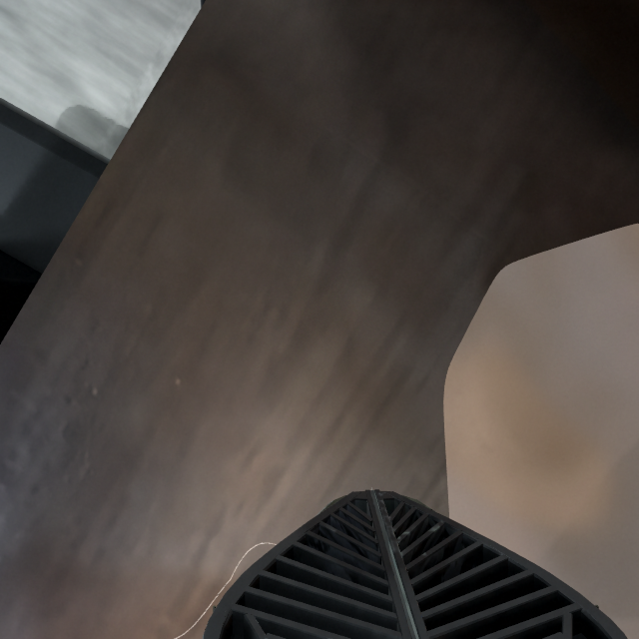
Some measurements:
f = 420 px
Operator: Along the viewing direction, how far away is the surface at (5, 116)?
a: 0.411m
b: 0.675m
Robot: b: 0.675m
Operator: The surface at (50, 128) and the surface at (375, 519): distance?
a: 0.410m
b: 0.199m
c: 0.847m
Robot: c: 0.847m
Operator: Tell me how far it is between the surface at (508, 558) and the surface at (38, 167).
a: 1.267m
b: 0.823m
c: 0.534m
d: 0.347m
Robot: b: 0.823m
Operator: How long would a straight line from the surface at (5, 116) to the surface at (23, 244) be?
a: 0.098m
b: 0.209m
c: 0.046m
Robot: b: 0.209m
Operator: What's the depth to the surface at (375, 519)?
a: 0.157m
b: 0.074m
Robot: b: 0.074m
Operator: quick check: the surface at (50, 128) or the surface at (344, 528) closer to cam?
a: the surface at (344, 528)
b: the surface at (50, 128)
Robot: a: the surface at (344, 528)
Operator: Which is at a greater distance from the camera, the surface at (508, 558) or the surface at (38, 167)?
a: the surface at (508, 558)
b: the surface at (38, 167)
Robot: b: the surface at (38, 167)
